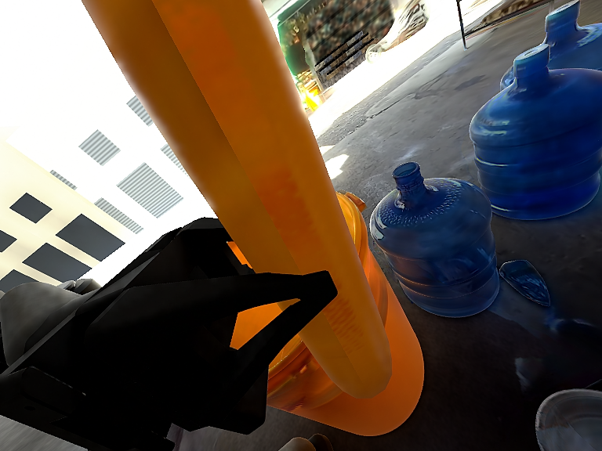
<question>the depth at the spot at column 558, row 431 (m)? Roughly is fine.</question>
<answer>0.26</answer>
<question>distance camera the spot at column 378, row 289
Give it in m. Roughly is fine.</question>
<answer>0.35</answer>
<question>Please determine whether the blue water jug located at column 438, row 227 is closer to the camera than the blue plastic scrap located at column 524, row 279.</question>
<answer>yep</answer>
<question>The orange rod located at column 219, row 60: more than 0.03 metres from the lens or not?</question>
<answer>yep</answer>
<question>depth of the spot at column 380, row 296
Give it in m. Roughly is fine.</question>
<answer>0.35</answer>
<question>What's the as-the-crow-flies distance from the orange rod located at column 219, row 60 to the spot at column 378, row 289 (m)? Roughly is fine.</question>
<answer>0.37</answer>
